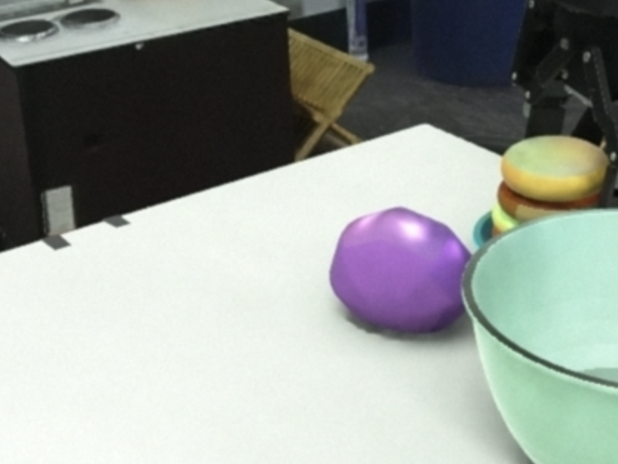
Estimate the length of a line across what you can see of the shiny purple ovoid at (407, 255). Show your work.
Actual size ≈ 6.4 cm
Endpoints: (384, 327), (422, 214)
Size in the image = sqrt((422 - 384)^2 + (327 - 214)^2) = 119 px
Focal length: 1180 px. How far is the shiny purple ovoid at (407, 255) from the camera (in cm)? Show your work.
Depth = focal length * actual size / size in the image = 1180 * 6.4 / 119 = 63.5 cm
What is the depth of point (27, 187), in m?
2.312
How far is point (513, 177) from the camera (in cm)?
66.2
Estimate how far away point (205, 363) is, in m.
0.618
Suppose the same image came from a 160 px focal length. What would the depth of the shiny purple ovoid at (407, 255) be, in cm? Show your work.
Depth = focal length * actual size / size in the image = 160 * 6.4 / 119 = 8.6 cm
